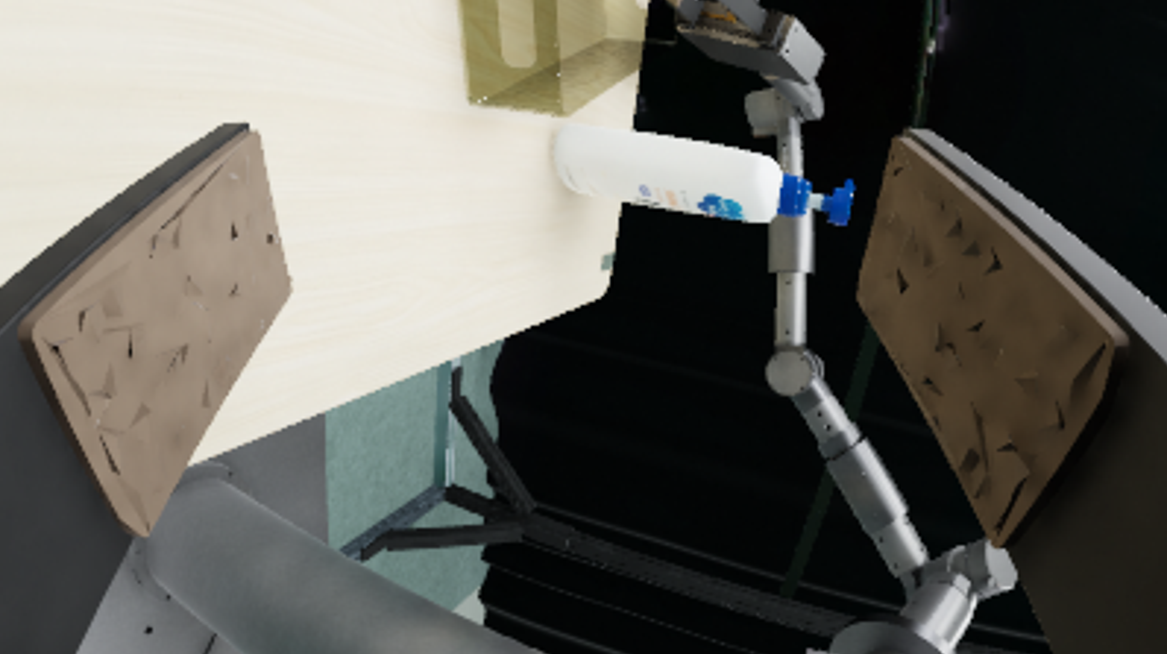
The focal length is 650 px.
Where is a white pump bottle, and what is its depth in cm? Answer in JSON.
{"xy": [687, 183], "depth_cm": 53.9}
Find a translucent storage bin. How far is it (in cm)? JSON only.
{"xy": [517, 36], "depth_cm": 48.1}
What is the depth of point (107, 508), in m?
0.047
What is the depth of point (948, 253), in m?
0.061
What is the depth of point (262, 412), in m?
0.337
